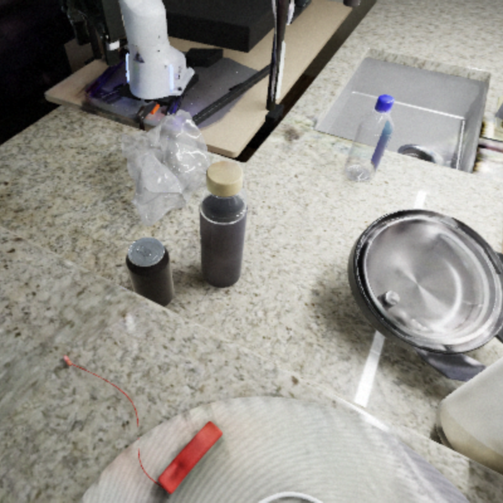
the bottle at pixel (229, 225) grip opening: 2.7 inches
the water bottle at pixel (374, 145) aperture needed: 2.6 inches
closer to viewer the water bottle at pixel (374, 145) vs the black can: The black can
